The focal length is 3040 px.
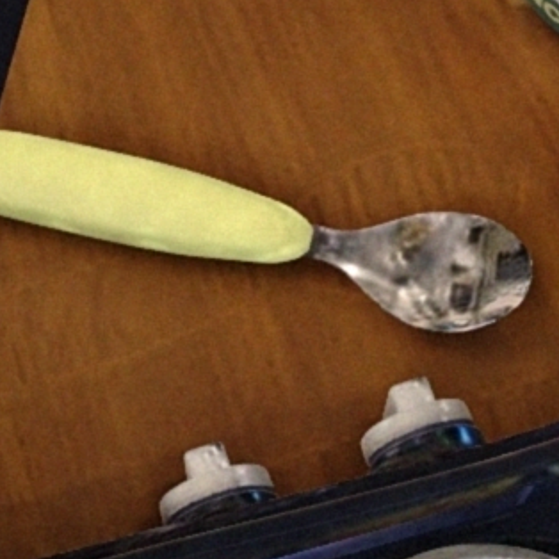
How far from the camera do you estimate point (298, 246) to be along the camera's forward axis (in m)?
0.741

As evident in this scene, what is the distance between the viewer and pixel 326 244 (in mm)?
744

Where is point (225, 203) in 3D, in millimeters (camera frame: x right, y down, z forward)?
(-13, -18, 740)

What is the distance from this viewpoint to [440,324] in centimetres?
73.8

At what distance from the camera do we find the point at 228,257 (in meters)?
0.743

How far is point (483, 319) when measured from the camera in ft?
2.410

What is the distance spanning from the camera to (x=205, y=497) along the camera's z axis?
2.271ft

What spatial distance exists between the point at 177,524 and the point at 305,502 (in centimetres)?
2.9

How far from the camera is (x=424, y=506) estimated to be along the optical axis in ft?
2.235

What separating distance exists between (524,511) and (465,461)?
19mm

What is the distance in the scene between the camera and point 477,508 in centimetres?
68.3

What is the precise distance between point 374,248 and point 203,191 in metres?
0.045

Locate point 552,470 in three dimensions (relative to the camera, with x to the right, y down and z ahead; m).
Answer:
(0.062, 0.043, 0.685)
